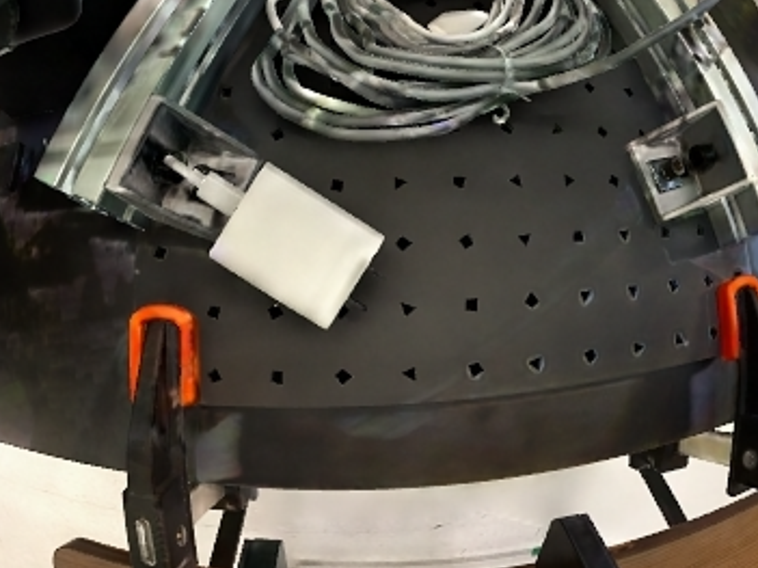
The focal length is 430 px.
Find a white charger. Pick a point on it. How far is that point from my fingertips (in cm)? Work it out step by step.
Where the fingertips would meet: at (417, 546), depth ≈ 7.7 cm
White charger: at (305, 258), depth ≈ 14.1 cm
Ahead = object depth - fingertip depth = 14.1 - 7.7 = 6.4 cm
Right of the fingertips ≈ -2.9 cm
Down from the fingertips ≈ -6.1 cm
Straight-line distance = sqrt(ahead^2 + right^2 + down^2) = sqrt(6.4^2 + (-2.9)^2 + (-6.1)^2) = 9.3 cm
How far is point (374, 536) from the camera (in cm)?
77.2
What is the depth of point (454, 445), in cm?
16.1
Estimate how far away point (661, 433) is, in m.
0.156
